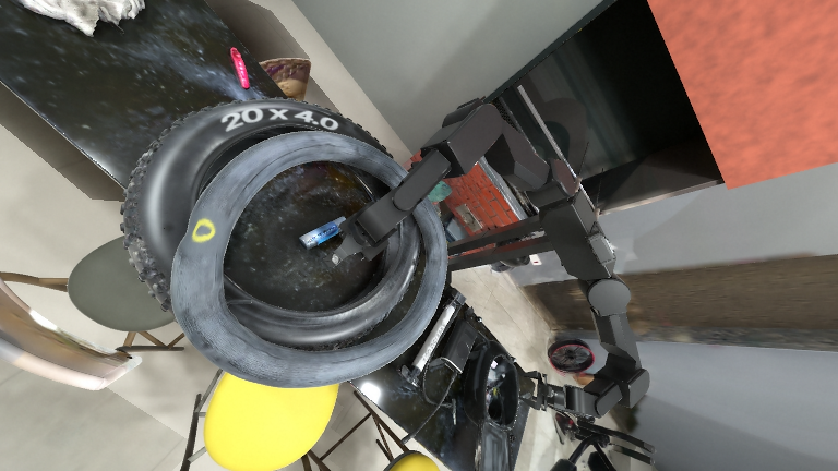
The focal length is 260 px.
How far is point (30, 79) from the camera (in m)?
0.424
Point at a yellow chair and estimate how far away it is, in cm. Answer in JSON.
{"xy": [405, 459], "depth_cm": 95.3}
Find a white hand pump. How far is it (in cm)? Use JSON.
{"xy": [418, 364], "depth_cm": 67.0}
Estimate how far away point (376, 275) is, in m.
0.697
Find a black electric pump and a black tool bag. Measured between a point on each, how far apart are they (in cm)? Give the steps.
Black electric pump: at (455, 359), depth ≈ 74.1 cm
Black tool bag: at (488, 361), depth ≈ 76.2 cm
Offset across the image ≈ 10.2 cm
Depth offset = 76.2 - 74.1 = 2.1 cm
Straight-line distance = √(offset across the image² + depth offset²) = √(10.2² + 2.1²) = 10.4 cm
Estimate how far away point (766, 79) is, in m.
0.781
